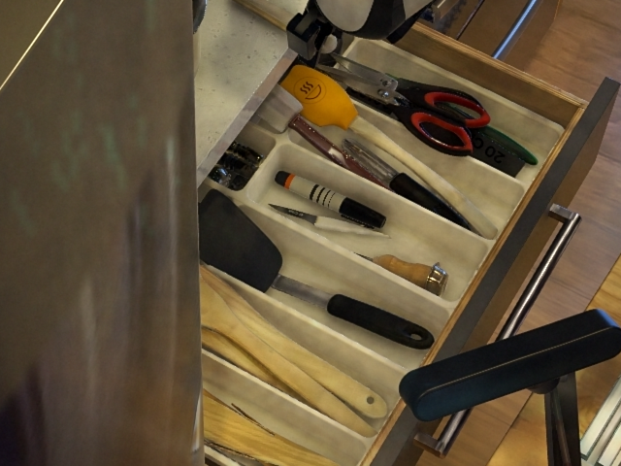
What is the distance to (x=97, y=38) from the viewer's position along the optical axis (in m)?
0.834

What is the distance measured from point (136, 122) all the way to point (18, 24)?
0.181 m

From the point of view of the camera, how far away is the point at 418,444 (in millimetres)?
1698

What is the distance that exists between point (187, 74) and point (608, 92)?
986 millimetres

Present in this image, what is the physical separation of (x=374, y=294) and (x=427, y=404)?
0.630 meters

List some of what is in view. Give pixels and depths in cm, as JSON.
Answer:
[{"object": "black spatula", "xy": [249, 252], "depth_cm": 186.3}, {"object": "wooden turner", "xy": [310, 367], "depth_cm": 179.5}, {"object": "red black kitchen scissors", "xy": [423, 114], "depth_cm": 194.5}, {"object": "drawer", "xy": [567, 113], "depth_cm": 194.4}, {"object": "wooden spatula", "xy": [271, 449], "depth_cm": 173.5}]

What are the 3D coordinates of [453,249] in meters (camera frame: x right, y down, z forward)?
(0.161, 0.019, 1.901)

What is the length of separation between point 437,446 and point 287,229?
1.050 ft

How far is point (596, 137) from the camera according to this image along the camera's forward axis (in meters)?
1.934

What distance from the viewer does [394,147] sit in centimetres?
192.9

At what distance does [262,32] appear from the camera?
1.870m

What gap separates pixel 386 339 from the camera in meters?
1.843

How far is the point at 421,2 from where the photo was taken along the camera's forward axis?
4.866ft

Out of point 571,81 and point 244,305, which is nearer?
point 244,305

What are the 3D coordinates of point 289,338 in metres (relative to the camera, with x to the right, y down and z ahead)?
(-0.023, 0.114, 1.835)

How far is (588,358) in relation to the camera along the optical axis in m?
1.271

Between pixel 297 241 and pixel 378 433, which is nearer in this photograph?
pixel 378 433

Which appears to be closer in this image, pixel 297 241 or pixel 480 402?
pixel 480 402
